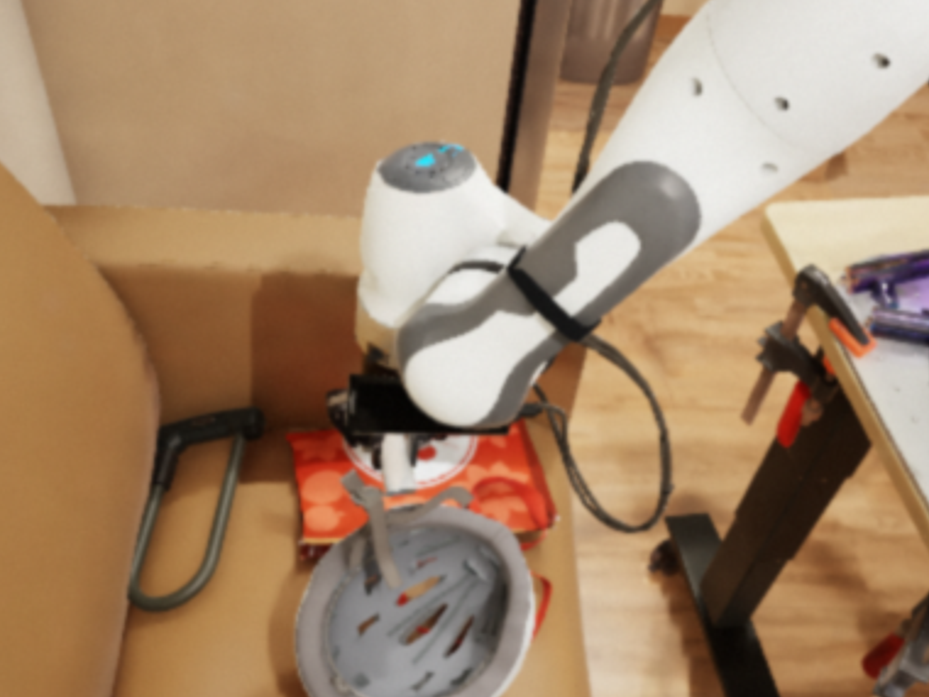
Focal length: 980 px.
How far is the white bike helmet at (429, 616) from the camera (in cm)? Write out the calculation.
Physical size ~ 21.6 cm
Edges: (310, 578), (527, 648)
Size in pixels = sqrt((527 - 310)**2 + (648 - 578)**2) = 228 px
Depth = focal length * physical size / size in pixels = 980 * 21.6 / 228 = 92.8 cm
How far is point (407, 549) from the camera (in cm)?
101.3
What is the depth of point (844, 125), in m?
0.504
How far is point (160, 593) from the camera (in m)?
1.098
